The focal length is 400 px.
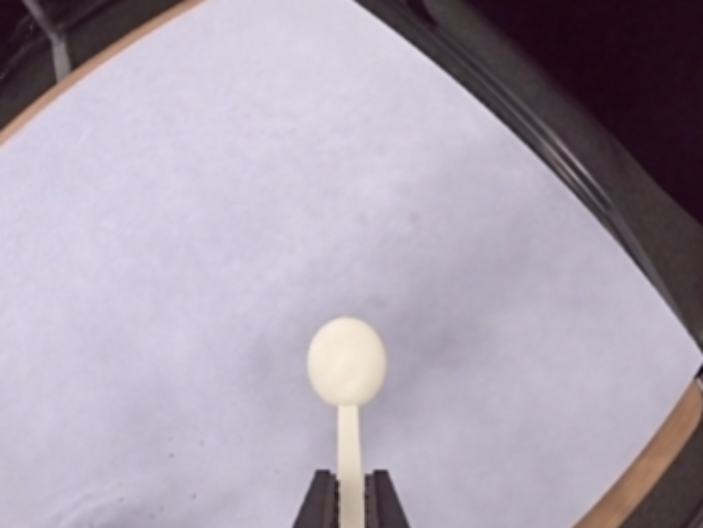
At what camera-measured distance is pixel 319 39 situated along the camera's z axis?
288 millimetres

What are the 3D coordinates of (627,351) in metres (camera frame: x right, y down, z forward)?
(0.179, 0.062, 0.219)

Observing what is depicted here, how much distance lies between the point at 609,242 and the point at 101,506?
0.38 meters

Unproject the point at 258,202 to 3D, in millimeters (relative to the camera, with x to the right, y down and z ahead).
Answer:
(-59, -38, 250)

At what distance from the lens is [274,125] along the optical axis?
26.5cm

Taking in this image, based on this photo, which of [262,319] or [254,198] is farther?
[254,198]

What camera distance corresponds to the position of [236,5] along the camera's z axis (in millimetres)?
304

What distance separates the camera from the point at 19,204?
0.25 m

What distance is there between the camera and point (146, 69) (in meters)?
0.28

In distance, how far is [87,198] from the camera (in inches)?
9.97

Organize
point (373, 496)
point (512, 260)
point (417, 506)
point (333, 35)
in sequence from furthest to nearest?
point (333, 35), point (512, 260), point (417, 506), point (373, 496)

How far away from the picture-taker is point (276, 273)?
238mm

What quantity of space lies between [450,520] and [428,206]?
0.629 ft

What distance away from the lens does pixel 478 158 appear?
0.26 metres

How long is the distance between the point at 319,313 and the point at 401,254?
2.34 inches

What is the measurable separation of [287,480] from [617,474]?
0.20 metres

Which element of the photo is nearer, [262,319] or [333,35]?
[262,319]
